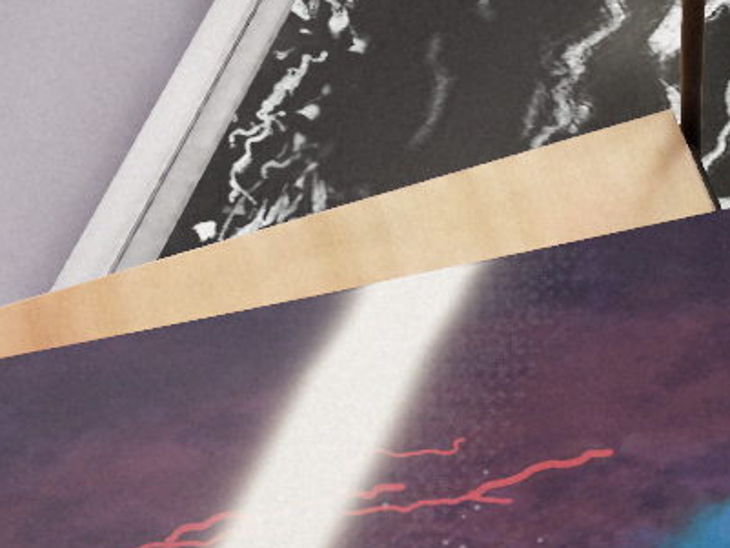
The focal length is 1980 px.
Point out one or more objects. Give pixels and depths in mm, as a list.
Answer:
- wooden shelf [354,248]: 342 mm

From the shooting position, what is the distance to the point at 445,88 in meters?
0.58

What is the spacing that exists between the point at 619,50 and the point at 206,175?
0.12 meters

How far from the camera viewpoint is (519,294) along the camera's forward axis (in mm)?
265

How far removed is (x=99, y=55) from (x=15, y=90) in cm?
4.9

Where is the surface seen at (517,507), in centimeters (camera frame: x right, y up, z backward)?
(1.9, -2.9, -24.8)

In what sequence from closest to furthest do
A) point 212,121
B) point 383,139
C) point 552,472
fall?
point 552,472 → point 383,139 → point 212,121

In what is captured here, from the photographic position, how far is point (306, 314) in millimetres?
269

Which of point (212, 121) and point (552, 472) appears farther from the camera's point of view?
point (212, 121)

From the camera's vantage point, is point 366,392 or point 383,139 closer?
point 366,392

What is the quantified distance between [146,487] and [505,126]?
1.062ft

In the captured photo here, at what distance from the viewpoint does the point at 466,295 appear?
0.875 feet

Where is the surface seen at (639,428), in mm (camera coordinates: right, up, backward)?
(35, -20, -251)

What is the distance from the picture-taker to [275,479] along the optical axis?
0.26m

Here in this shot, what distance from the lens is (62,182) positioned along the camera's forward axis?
2.075 feet

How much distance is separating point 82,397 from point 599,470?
0.232ft

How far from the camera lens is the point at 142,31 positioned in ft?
2.16

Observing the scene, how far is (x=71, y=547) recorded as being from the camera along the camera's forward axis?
0.837 feet
